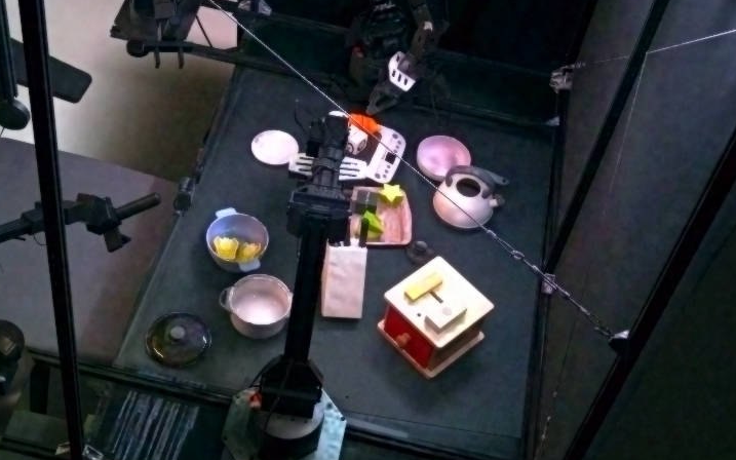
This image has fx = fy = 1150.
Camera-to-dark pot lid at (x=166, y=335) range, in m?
From where the picture was taken, the dark pot lid at (x=166, y=335) is about 2.11 meters away.
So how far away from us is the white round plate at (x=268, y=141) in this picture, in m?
By my estimate, the white round plate at (x=268, y=141) is 2.46 meters from the camera.
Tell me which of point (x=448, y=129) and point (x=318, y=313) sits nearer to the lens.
Depth-wise, of point (x=448, y=129) and point (x=318, y=313), the nearer is point (x=318, y=313).
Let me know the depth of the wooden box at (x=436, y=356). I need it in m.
The depth at the wooden box at (x=436, y=356) is 2.11 meters.
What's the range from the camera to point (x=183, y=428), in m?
Point (x=183, y=428) has a depth from the camera of 2.02 meters.
